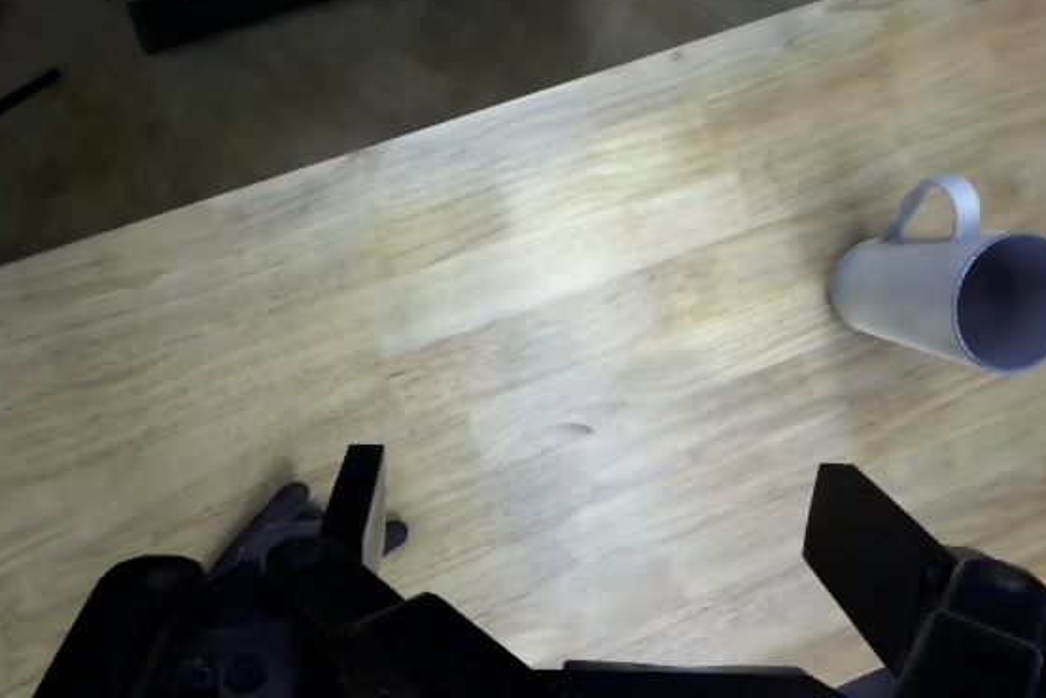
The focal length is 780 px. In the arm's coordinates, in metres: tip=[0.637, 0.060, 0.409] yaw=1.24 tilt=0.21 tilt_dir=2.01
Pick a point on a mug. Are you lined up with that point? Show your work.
Mug: at (939, 288)
Spot straight below the gripper: (417, 297)
Offset right in the image ≈ 0.299 m
Offset up in the image ≈ 0.025 m
Image right, in the arm's axes = (cos(yaw), sin(yaw)) = (cos(1.24), sin(1.24)) = (0.325, 0.946)
Image up, in the arm's axes = (-sin(yaw), cos(yaw)) = (-0.946, 0.325)
Move = offset right × image right + offset up × image up = 0.299 × (0.325, 0.946) + 0.025 × (-0.946, 0.325) = (0.074, 0.291) m
Goal = tip + move = (0.637, 0.060) + (0.074, 0.291) = (0.711, 0.351) m
Distance to move = √(0.074² + 0.291²) = 0.300 m
Lined up (within 0.02 m)? 0.300 ≥ 0.02, so no
